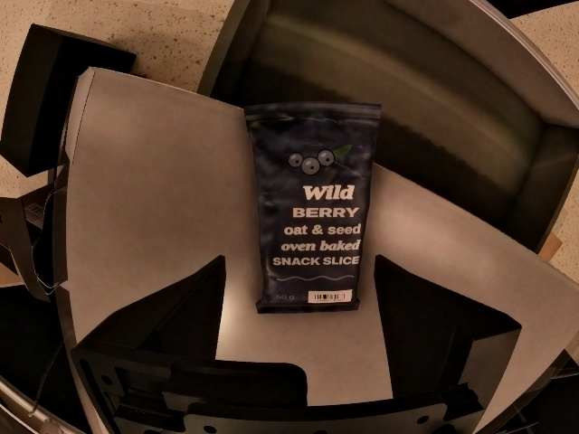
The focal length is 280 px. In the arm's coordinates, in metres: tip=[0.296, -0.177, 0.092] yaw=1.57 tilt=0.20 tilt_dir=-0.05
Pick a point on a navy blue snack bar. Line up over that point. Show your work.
Navy blue snack bar: at (303, 154)
Going straight down, the gripper lands at: (299, 249)
Error right in the picture ≈ 0.001 m
Error up in the picture ≈ 0.052 m
Picture right, in the arm's axes = (cos(yaw), sin(yaw)) = (cos(1.57), sin(1.57)) = (0.001, 1.000)
Picture up, in the arm's axes = (-sin(yaw), cos(yaw)) = (-1.000, 0.001)
Move = error right × picture right + error up × picture up = 0.001 × (0.001, 1.000) + 0.052 × (-1.000, 0.001) = (-0.052, 0.001) m
Target = tip + move = (0.296, -0.177) + (-0.052, 0.001) = (0.244, -0.176) m
Length of the move = √((-0.052)² + 0.001²) = 0.052 m
Lined up before the move (within 0.02 m)? 0.052 ≥ 0.02, so no
